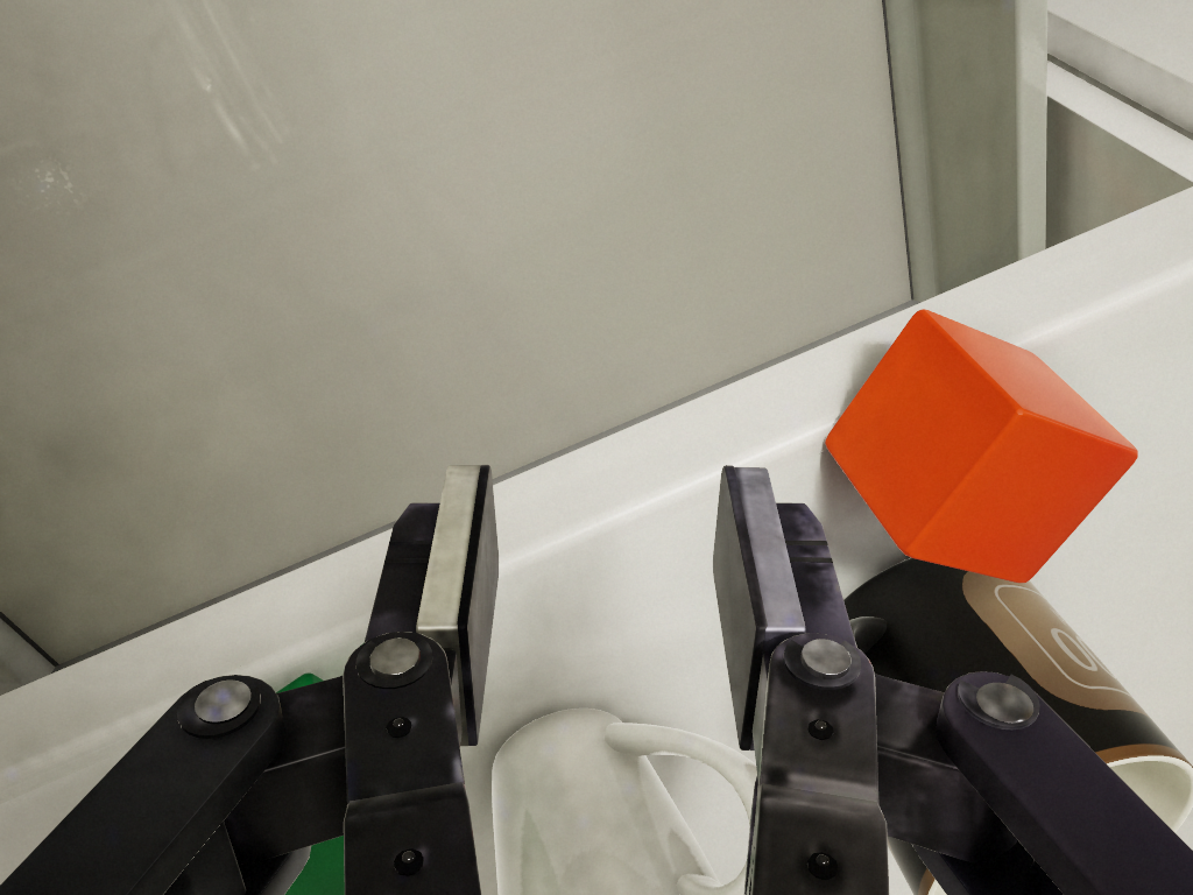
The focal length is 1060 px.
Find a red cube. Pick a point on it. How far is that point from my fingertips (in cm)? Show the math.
Where the fingertips would meet: pixel (605, 514), depth ≈ 16.5 cm
Red cube: pixel (972, 446), depth ≈ 26.4 cm
Ahead = object depth - fingertip depth = 26.4 - 16.5 = 9.9 cm
Right of the fingertips ≈ 9.2 cm
Down from the fingertips ≈ -1.0 cm
Total distance = √(ahead² + right² + down²) = √(9.9² + 9.2² + (-1.0)²) = 13.6 cm
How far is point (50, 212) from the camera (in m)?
0.404
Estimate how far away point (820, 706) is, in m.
0.115
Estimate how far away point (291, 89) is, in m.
0.402
